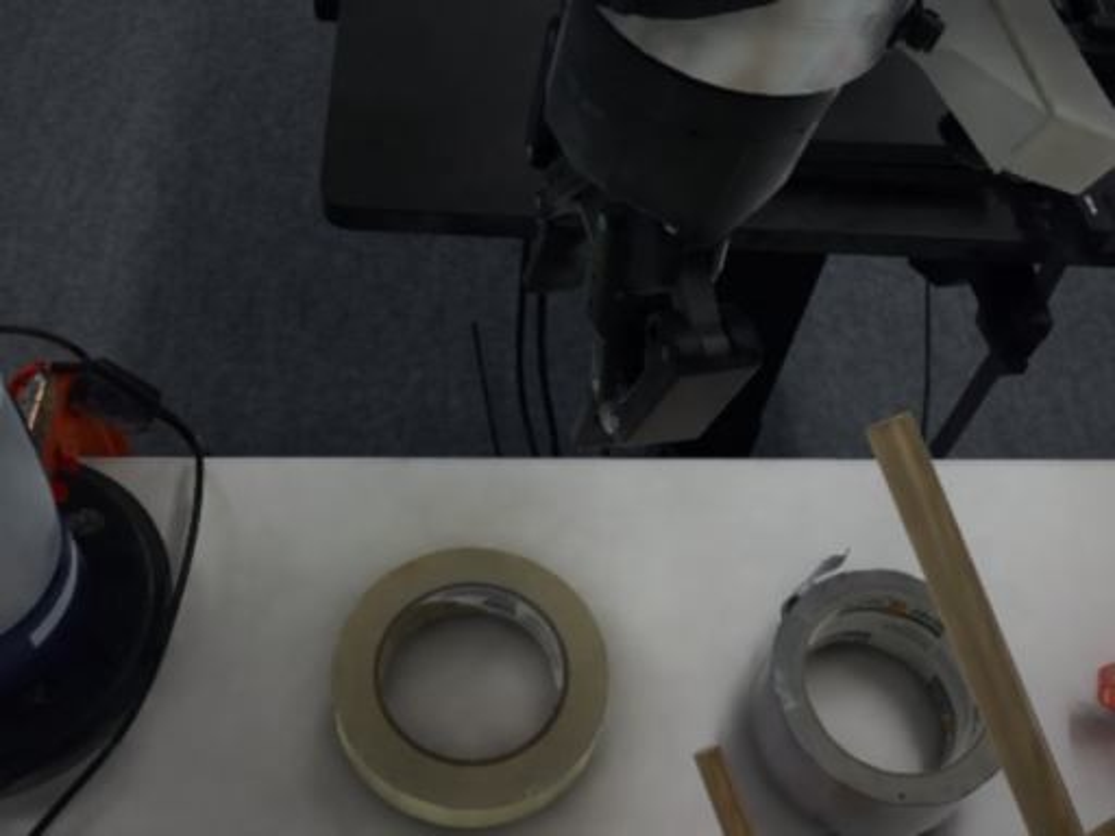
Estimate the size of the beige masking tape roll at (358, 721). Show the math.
Physical size ≈ 11.9 cm
Edges: (470, 546), (470, 826)
Size in pixels = 826 - 546 = 280 px
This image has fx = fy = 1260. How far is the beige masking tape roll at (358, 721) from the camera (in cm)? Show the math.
Depth = focal length * physical size / size in pixels = 1260 * 11.9 / 280 = 53.5 cm
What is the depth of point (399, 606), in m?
0.539
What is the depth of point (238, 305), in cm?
156.5
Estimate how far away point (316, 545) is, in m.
0.579
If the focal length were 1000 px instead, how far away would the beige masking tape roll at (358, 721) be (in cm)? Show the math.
Depth = focal length * physical size / size in pixels = 1000 * 11.9 / 280 = 42.5 cm
